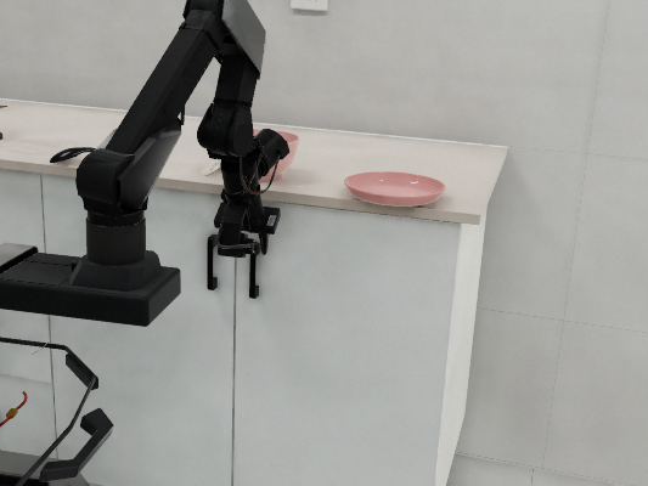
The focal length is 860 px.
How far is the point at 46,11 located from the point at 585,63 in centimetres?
130.9

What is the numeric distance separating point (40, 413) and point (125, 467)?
0.21 m

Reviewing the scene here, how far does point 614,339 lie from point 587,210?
1.028 ft

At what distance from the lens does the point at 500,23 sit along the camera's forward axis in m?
1.86

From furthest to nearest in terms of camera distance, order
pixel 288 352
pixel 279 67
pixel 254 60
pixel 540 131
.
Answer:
pixel 279 67 > pixel 540 131 > pixel 288 352 > pixel 254 60

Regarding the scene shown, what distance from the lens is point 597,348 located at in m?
2.00

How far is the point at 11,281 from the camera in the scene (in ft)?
3.74

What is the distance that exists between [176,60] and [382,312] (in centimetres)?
57.6

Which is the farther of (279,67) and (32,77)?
(32,77)

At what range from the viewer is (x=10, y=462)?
158.7cm

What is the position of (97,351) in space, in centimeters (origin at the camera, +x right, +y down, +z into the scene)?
(-44.8, 21.6, 169.1)

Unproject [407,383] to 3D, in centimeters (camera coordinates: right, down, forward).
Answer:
(14.9, 24.9, 152.2)

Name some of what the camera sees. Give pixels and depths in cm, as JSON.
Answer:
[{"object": "pink plate", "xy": [388, 182], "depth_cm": 153.0}]

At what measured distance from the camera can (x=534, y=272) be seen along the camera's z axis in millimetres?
1993

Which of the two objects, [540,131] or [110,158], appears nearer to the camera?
[110,158]

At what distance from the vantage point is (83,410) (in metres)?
1.74

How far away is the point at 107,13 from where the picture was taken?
82.78 inches

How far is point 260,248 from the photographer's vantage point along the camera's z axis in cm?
152.4
